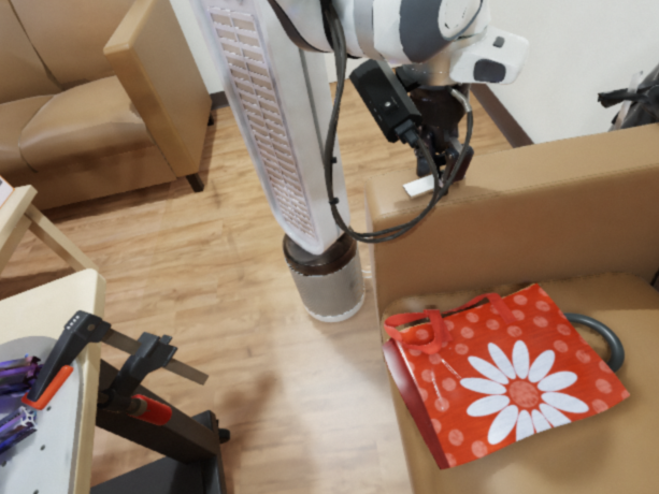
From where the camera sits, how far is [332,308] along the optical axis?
3.862 feet

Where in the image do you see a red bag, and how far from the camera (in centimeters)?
(521, 358), 58.0 centimeters

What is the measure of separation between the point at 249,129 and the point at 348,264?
1.491 ft

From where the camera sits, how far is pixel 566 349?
0.580m

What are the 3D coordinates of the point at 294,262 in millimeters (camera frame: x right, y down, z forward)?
(-100, 44, 1028)

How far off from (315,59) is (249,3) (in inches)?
5.27

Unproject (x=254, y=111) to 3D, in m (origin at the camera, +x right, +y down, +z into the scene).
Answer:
(-0.153, -0.273, 0.749)

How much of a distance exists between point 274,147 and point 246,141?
93mm

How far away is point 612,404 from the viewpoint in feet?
1.765

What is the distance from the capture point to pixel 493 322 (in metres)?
0.625

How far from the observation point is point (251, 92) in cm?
71.0

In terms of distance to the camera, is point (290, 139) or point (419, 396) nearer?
point (419, 396)

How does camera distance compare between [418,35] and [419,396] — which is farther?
[419,396]

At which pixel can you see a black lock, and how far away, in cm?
(600, 328), 63.3 cm

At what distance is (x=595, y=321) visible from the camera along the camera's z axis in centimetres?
64.0

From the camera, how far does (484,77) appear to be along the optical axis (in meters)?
0.403

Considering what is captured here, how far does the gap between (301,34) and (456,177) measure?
0.858 feet

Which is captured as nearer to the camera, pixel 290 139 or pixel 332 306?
pixel 290 139

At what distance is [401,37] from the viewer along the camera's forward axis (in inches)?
12.12
